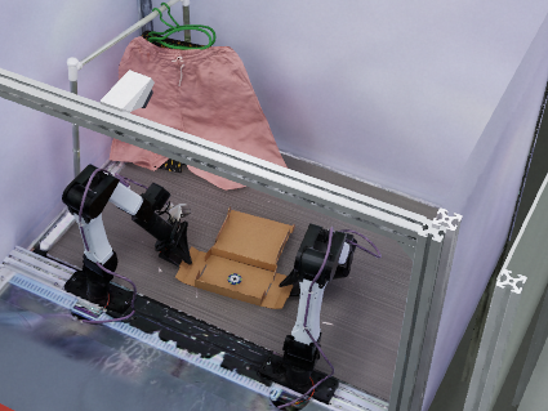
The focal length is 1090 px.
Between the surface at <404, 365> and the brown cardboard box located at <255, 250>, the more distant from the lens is the brown cardboard box located at <255, 250>.
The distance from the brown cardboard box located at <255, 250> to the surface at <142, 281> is one foot.
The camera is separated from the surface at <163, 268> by ten feet.
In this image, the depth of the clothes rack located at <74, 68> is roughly nine feet.
